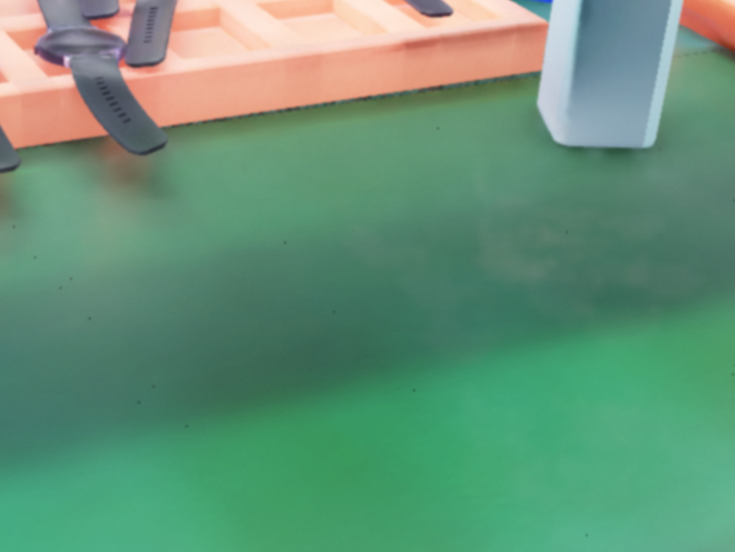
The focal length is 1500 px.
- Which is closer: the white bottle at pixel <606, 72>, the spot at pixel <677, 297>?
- Out of the white bottle at pixel <606, 72> and the spot at pixel <677, 297>, closest to the camera is the spot at pixel <677, 297>.
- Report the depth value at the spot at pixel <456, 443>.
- The depth of the spot at pixel <456, 443> is 53.9cm.
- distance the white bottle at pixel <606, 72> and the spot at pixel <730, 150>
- The 3D distance between the white bottle at pixel <606, 72> and the spot at pixel <730, 150> comes to 8.5cm.
